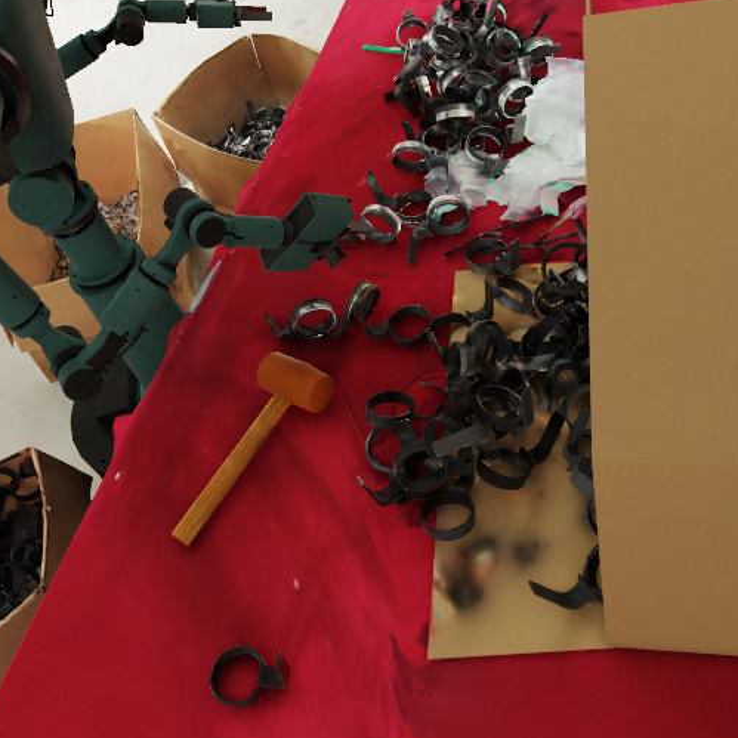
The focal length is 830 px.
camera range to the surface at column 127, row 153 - 2.67 m
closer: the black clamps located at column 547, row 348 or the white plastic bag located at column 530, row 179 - the black clamps
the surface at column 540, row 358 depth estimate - 1.15 m
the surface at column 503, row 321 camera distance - 1.28 m
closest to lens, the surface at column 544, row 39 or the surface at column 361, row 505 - the surface at column 361, row 505
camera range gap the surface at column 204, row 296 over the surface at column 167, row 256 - 0.31 m
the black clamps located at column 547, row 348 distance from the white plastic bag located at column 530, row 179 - 0.37 m
